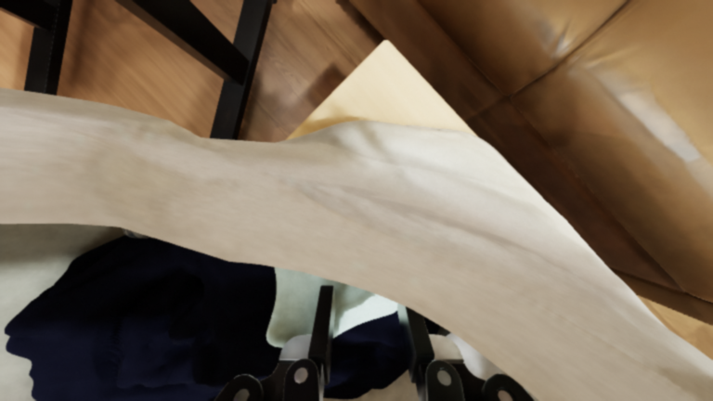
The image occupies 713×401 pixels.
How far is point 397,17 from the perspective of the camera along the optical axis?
21.35 inches

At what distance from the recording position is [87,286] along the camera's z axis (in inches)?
5.52

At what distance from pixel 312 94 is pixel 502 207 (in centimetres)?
76.3

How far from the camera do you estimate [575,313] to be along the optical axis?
62 mm

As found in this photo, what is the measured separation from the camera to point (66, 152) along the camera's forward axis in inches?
0.92

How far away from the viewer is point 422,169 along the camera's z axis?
233mm

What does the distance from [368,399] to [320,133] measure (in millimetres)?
306

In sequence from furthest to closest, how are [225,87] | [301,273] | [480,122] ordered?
[225,87] → [480,122] → [301,273]

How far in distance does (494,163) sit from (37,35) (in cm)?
143.8

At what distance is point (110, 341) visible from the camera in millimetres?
160

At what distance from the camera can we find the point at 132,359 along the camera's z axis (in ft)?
0.524

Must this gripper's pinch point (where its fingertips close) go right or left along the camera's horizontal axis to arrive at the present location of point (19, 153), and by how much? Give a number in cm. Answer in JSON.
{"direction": "left", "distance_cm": 3.6}

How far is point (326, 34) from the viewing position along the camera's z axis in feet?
2.507

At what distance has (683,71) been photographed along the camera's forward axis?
30.2 cm

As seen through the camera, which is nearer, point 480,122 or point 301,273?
point 301,273

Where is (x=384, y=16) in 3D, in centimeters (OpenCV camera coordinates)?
(7.7, -49.9, 57.9)

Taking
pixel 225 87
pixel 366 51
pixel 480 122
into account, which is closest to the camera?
pixel 480 122

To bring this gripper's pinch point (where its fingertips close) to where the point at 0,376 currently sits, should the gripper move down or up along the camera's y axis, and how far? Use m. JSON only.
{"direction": "down", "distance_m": 0.070}

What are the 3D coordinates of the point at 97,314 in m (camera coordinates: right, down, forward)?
(-0.177, 0.078, 0.146)

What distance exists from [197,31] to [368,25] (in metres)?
0.533

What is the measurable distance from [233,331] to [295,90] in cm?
81.6

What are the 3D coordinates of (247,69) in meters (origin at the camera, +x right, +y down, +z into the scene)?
(-0.357, -0.430, 0.699)

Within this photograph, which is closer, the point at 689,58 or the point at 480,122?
the point at 689,58

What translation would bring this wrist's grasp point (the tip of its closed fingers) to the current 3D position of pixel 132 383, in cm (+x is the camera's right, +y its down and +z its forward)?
(-17.0, 8.0, 3.4)

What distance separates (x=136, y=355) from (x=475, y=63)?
25.61 inches

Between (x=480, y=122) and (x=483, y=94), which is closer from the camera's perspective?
(x=483, y=94)

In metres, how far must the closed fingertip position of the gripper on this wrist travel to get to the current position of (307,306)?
0.036
